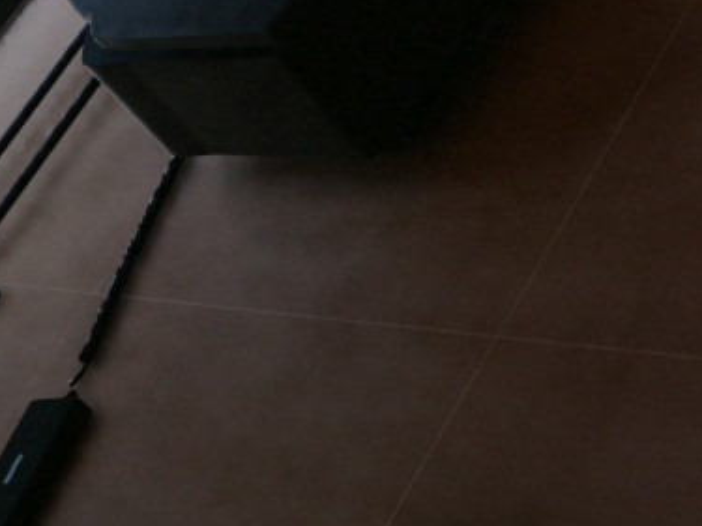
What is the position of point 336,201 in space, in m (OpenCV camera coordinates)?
(-0.018, -0.075, 2.108)

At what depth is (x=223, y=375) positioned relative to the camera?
200.8 cm

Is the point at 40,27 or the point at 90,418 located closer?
the point at 90,418

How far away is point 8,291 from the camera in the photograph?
249.3 cm

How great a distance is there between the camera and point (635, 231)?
172.8 cm

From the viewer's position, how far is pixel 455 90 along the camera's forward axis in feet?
6.910

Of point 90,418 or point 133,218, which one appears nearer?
point 90,418

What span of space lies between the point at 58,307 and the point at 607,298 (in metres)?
0.936

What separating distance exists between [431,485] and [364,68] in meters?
0.509

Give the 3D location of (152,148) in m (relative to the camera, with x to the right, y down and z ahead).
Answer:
(-0.287, -0.165, 2.509)

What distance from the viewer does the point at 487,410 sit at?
1.686 metres

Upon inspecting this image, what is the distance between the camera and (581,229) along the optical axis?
1.782 meters

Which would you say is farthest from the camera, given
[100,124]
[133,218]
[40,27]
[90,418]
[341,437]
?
[40,27]

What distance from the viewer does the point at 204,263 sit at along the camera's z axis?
2.203 metres

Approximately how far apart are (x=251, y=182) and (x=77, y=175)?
1.453 ft

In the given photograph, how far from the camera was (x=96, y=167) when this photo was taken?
2.584 meters

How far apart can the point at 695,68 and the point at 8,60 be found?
1599 millimetres
